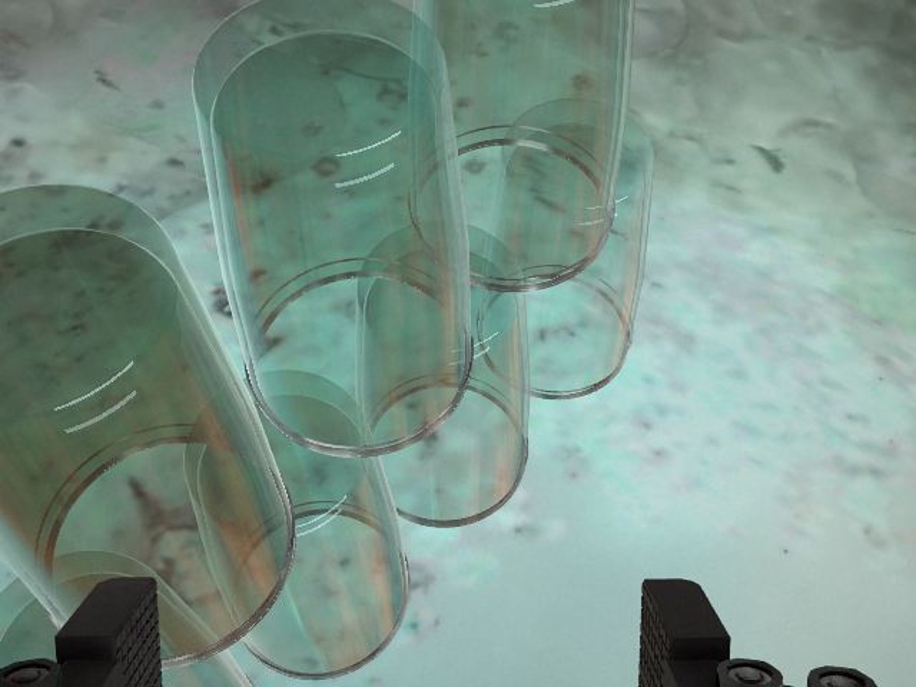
Measured against the claw, the glass at (285, 133) lies left.
The range from the camera to the glass at (285, 133) is one hundred ninety-eight millimetres.
